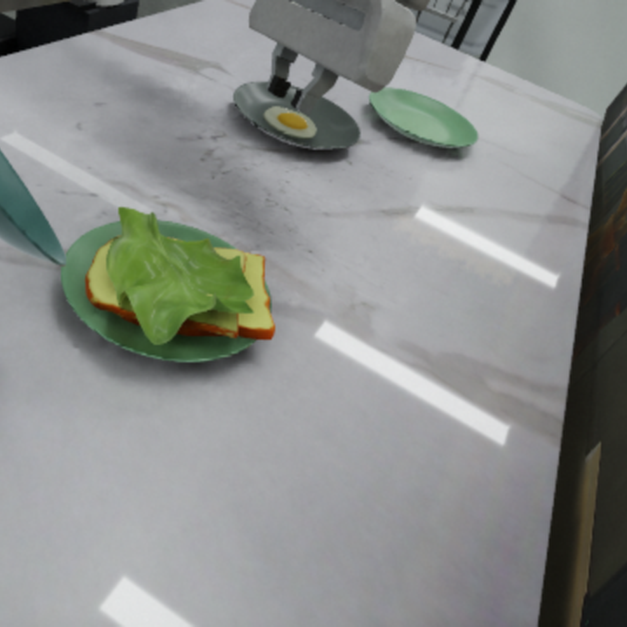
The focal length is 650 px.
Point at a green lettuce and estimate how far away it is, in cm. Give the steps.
Location: (176, 274)
Endpoints: (113, 285), (214, 250)
Size in pixels = √((214 - 113)² + (285 - 250)²) = 107 px
Physical size ≈ 9.1 cm
Distance from the camera = focal length · physical size / size in pixels = 650 · 9.1 / 107 = 55.3 cm
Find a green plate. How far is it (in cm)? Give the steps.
Location: (401, 108)
Endpoints: (369, 97), (477, 140)
Size in pixels = √((477 - 369)² + (140 - 97)²) = 116 px
Physical size ≈ 17.6 cm
Distance from the camera = focal length · physical size / size in pixels = 650 · 17.6 / 116 = 98.6 cm
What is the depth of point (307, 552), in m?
0.419
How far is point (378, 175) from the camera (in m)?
0.856
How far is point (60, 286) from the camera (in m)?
0.538
